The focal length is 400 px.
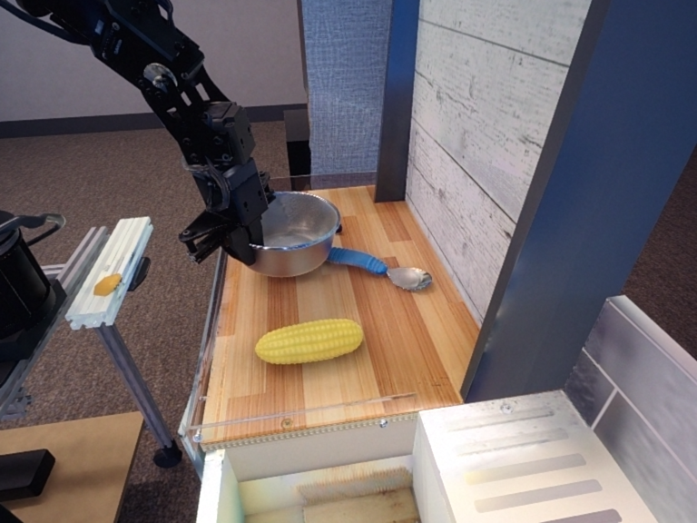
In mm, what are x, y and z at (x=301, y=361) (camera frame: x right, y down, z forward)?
(-39, 83, 328)

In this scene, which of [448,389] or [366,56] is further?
[366,56]

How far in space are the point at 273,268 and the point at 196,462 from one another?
0.571 ft

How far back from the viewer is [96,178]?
1932mm

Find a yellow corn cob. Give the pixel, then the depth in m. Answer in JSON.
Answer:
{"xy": [271, 348], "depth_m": 0.318}

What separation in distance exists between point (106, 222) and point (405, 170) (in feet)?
4.82

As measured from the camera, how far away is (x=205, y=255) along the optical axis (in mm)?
325

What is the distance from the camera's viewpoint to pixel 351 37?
0.54 meters

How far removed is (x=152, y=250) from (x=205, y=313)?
43.7 centimetres

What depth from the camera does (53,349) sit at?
105.1cm

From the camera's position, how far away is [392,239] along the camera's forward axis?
0.49m

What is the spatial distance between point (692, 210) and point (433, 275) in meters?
1.73

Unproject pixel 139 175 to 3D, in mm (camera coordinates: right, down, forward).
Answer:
(-1027, -421, 1949)

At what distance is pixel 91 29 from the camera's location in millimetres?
231

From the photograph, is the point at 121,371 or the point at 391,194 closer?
the point at 391,194

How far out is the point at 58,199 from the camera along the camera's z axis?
1758 mm

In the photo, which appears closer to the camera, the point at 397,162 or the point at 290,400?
the point at 290,400

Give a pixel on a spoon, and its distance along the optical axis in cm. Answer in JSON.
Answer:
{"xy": [407, 275], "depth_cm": 42.8}

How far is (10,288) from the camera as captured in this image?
0.33 metres
